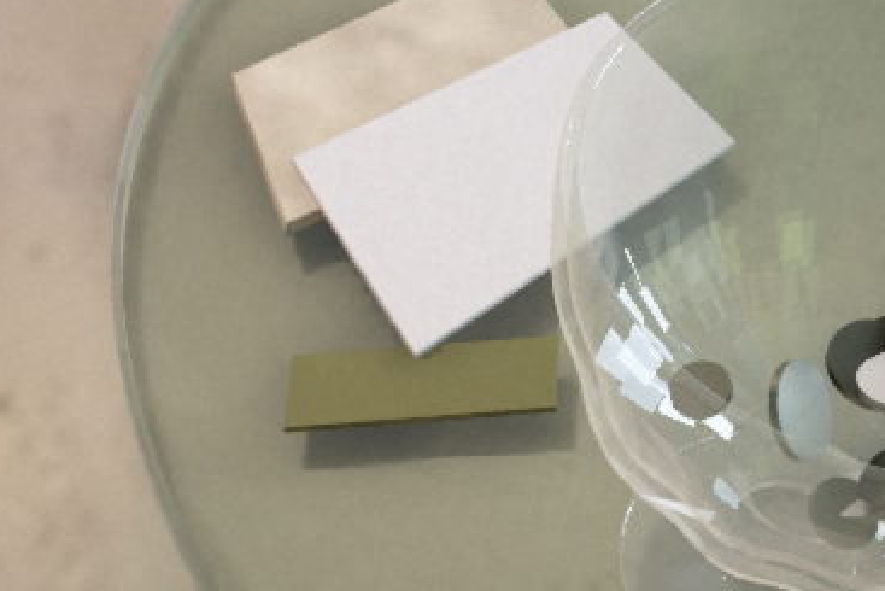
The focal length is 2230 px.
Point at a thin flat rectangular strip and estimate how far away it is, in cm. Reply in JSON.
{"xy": [500, 379], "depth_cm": 40.0}
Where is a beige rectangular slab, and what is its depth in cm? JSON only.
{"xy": [471, 6], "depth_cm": 45.9}
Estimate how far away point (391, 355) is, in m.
0.40
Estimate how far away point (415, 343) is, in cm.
40.2
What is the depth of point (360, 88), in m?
0.44
